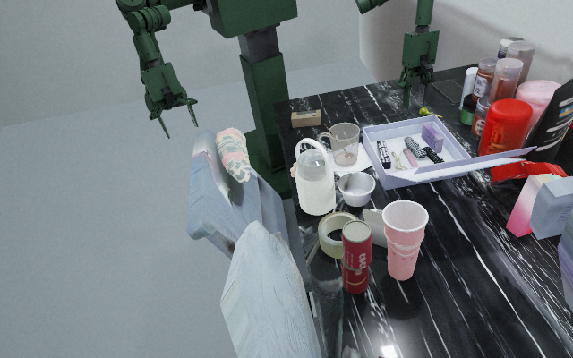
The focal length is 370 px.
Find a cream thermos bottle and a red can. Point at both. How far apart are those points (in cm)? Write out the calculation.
Cream thermos bottle: at (309, 196), depth: about 91.0 cm
Red can: at (356, 242), depth: about 64.6 cm
Difference across the image: about 9.5 cm
Depth difference = 91.0 - 64.6 = 26.4 cm
Straight-line distance = sqrt(difference across the image^2 + depth difference^2) = sqrt(9.5^2 + 26.4^2) = 28.1 cm
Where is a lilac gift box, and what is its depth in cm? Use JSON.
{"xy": [455, 157], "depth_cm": 102.3}
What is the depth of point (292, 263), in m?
0.813
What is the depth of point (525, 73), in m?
0.987
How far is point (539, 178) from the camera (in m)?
0.722
